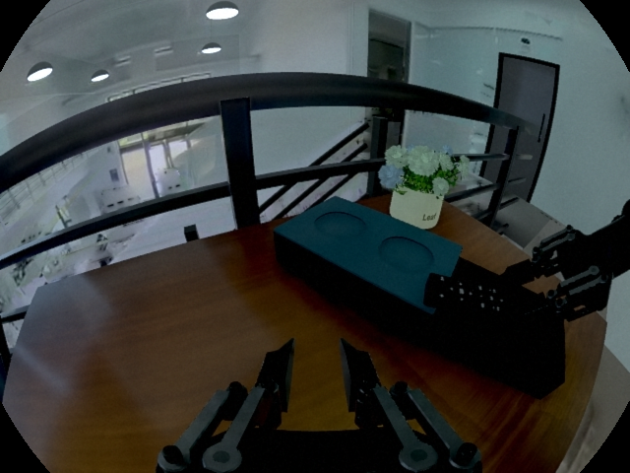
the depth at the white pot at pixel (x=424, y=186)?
44.9 centimetres.

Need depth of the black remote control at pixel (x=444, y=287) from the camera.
20.4 centimetres, roughly.

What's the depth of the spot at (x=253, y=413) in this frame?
It's about 6.2 centimetres away.

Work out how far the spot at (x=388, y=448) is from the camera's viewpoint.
The spot at (x=388, y=448) sits about 5.1 centimetres away.

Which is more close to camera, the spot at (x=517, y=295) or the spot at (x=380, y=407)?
The spot at (x=380, y=407).

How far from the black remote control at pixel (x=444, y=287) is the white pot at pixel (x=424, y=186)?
The distance is about 30.2 centimetres.

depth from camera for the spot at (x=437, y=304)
It's roughly 19.4 centimetres from the lens.

